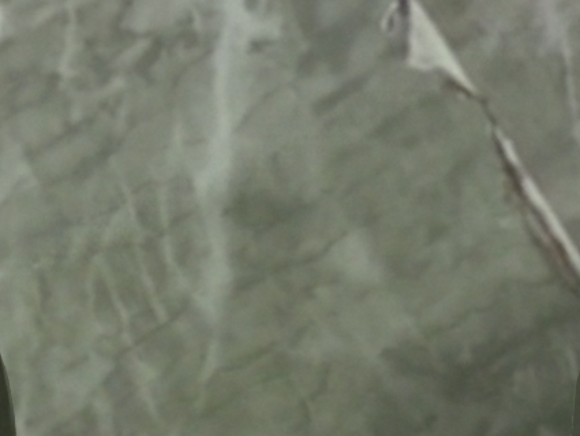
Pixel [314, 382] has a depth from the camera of 18.7 cm.
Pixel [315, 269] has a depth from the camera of 19.4 cm.
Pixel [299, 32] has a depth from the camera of 21.0 cm.
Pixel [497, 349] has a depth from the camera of 18.8 cm.
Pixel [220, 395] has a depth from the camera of 18.6 cm.
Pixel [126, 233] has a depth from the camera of 19.7 cm.
